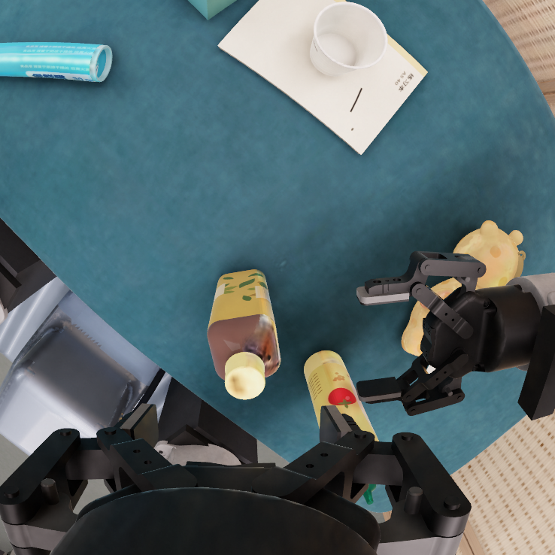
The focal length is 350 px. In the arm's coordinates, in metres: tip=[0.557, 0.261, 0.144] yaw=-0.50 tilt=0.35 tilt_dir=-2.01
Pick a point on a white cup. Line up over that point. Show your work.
White cup: at (334, 50)
Where the gripper would land: (240, 322)
Gap right in the image ~ 0.103 m
Gap up in the image ~ 0.264 m
Image right, in the arm's axes = (cos(yaw), sin(yaw)) = (cos(-0.50), sin(-0.50)) = (0.878, -0.479)
Image up, in the arm's axes = (-sin(yaw), cos(yaw)) = (0.479, 0.878)
Move = gap right * image right + gap up * image up = 0.103 * (0.878, -0.479) + 0.264 * (0.479, 0.878) = (0.217, 0.182) m
Goal = tip + move = (0.557, 0.261) + (0.217, 0.182) = (0.774, 0.443) m
Length of the move = sqrt(0.217**2 + 0.182**2) = 0.283 m
Lined up to begin with (within 0.02 m)? 0.283 >= 0.02, so no
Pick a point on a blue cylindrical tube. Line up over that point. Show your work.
Blue cylindrical tube: at (96, 62)
Where the gripper would land: (240, 322)
Gap right in the image ~ -0.155 m
Gap up in the image ~ 0.249 m
Image right, in the arm's axes = (cos(yaw), sin(yaw)) = (cos(-0.50), sin(-0.50)) = (0.878, -0.479)
Image up, in the arm's axes = (-sin(yaw), cos(yaw)) = (0.479, 0.878)
Move = gap right * image right + gap up * image up = -0.155 * (0.878, -0.479) + 0.249 * (0.479, 0.878) = (-0.017, 0.293) m
Goal = tip + move = (0.557, 0.261) + (-0.017, 0.293) = (0.540, 0.554) m
Length of the move = sqrt((-0.017)**2 + 0.293**2) = 0.293 m
Lined up to begin with (within 0.02 m)? 0.293 >= 0.02, so no
